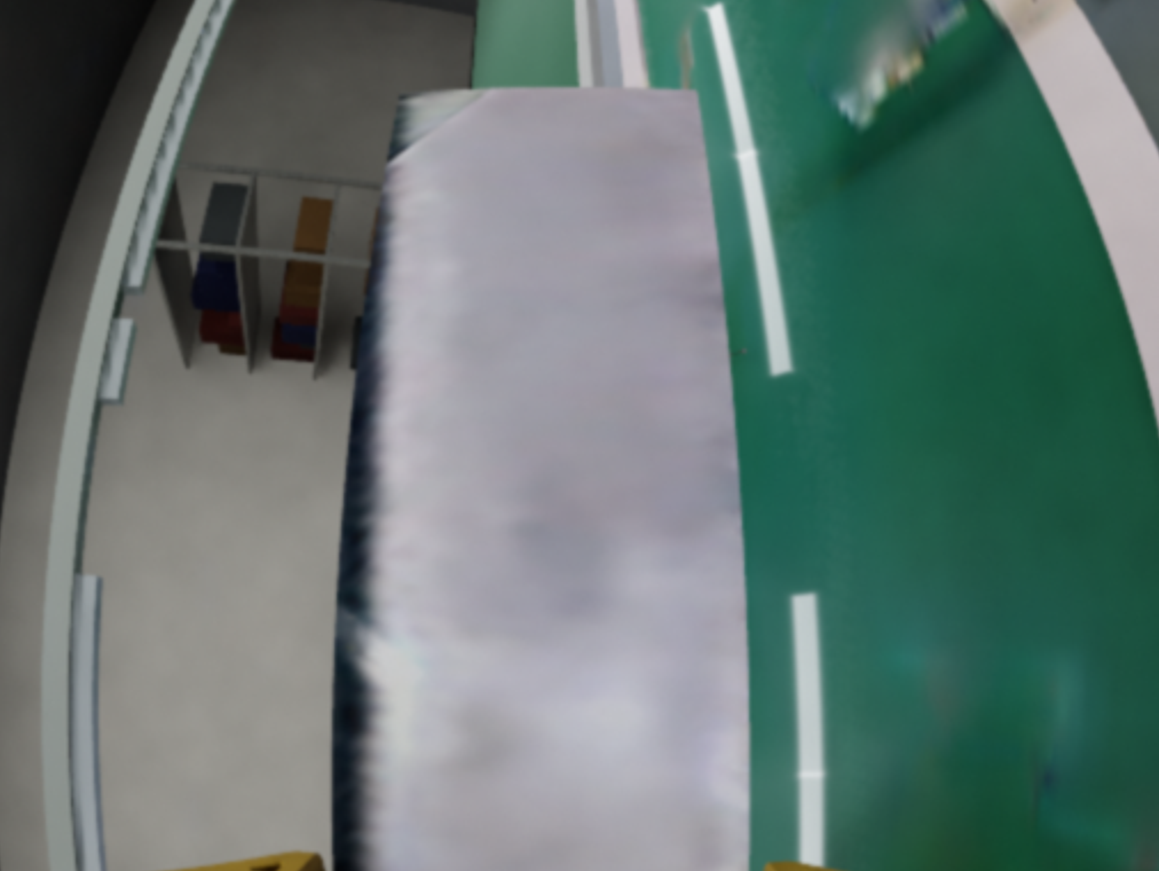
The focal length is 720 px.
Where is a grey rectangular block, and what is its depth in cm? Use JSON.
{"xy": [543, 377], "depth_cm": 14.6}
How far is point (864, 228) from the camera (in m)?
0.375
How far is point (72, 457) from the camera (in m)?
0.826
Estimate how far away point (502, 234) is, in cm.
15.8
